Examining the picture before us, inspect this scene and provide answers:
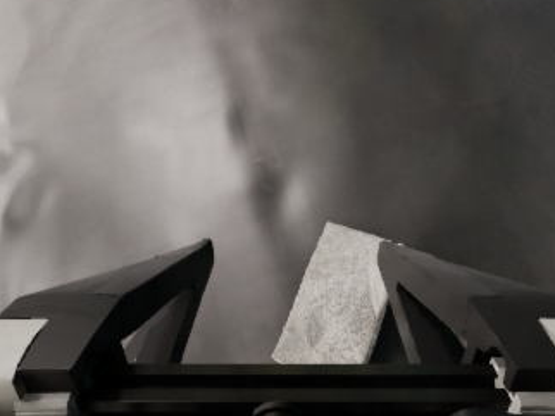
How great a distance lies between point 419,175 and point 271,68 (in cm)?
18.1

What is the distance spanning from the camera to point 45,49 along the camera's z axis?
0.489 metres

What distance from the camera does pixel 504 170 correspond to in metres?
0.299

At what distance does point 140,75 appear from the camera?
43.7 cm

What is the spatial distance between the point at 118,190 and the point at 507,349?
361mm

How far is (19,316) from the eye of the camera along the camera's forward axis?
8.8 cm

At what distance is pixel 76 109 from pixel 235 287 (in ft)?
0.884

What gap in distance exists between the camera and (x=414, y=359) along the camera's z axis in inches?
4.75

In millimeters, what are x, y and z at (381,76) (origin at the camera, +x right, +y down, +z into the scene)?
(96, -115, 362)

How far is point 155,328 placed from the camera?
13.3 cm

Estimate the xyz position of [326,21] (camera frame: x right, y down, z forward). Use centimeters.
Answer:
(5.1, -18.1, 40.6)

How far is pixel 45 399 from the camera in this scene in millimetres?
77

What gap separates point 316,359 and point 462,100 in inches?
9.62

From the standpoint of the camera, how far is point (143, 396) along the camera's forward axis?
8.0 centimetres

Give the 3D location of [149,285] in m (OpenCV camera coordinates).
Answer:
(-0.033, 0.021, 0.106)

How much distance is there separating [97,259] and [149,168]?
0.093 meters

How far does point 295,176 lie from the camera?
13.43 inches
